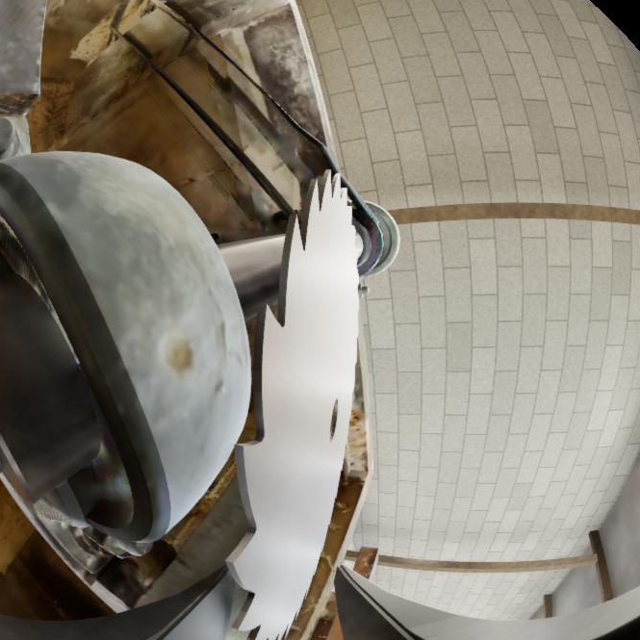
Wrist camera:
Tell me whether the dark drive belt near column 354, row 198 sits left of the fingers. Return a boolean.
false
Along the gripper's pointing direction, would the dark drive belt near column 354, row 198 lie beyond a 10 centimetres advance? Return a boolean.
true
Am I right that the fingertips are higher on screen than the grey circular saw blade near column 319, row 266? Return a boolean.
false
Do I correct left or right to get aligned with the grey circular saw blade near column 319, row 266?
right
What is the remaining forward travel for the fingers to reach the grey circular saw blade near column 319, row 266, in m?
~0.059 metres
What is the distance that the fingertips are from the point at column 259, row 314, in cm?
~9.0 centimetres
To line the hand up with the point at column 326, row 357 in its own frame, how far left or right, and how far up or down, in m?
0.021 metres right; 0.054 metres up
